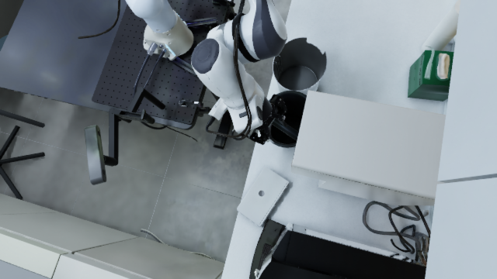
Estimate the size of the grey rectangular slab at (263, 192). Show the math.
Real span ≈ 17.2 cm
Edges: (247, 217), (276, 174)
Span in the image = √((276 − 247)² + (217 − 174)²) = 52 px
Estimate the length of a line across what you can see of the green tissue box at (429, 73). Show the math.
Real span ≈ 16.7 cm
Edges: (426, 99), (433, 49)
Span in the image = √((433 − 426)² + (99 − 49)²) = 50 px
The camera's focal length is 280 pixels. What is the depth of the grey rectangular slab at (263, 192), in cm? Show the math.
Depth = focal length × real span / span in the image = 280 × 17.2 / 52 = 92.6 cm
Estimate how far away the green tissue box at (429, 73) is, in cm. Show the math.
Depth = focal length × real span / span in the image = 280 × 16.7 / 50 = 93.5 cm
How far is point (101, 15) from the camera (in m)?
1.362
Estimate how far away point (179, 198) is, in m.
1.881
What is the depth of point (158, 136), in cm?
200.3
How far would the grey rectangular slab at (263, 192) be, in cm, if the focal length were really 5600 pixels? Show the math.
Depth = focal length × real span / span in the image = 5600 × 17.2 / 52 = 1852.3 cm
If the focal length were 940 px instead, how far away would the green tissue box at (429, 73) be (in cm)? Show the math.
Depth = focal length × real span / span in the image = 940 × 16.7 / 50 = 314.0 cm
